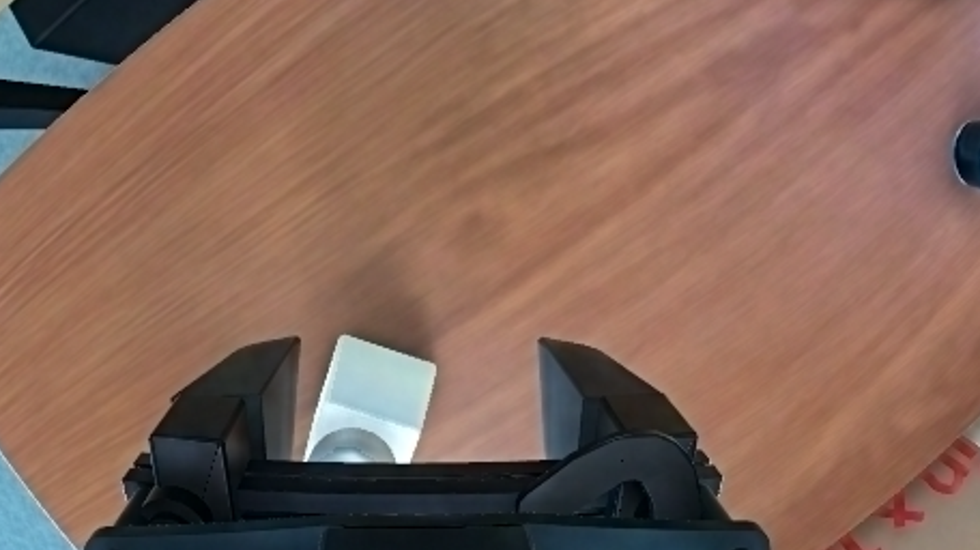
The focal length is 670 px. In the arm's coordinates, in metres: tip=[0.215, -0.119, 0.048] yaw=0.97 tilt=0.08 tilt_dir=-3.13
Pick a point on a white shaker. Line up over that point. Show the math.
White shaker: pixel (387, 411)
Going straight down, the gripper lands at: (425, 292)
Error right in the picture ≈ -0.010 m
Error up in the picture ≈ -0.024 m
Picture right, in the arm's axes = (cos(yaw), sin(yaw)) = (cos(0.97), sin(0.97)) = (0.565, 0.825)
Picture up, in the arm's axes = (-sin(yaw), cos(yaw)) = (-0.825, 0.565)
Move = error right * picture right + error up * picture up = -0.010 * (0.565, 0.825) + (-0.024) * (-0.825, 0.565) = (0.014, -0.022) m
New position = tip + move = (0.215, -0.119) + (0.014, -0.022) = (0.229, -0.141) m
Distance to move = sqrt(0.014^2 + (-0.022)^2) = 0.026 m
Lined up before moving (within 0.02 m)? 0.026 >= 0.02, so no
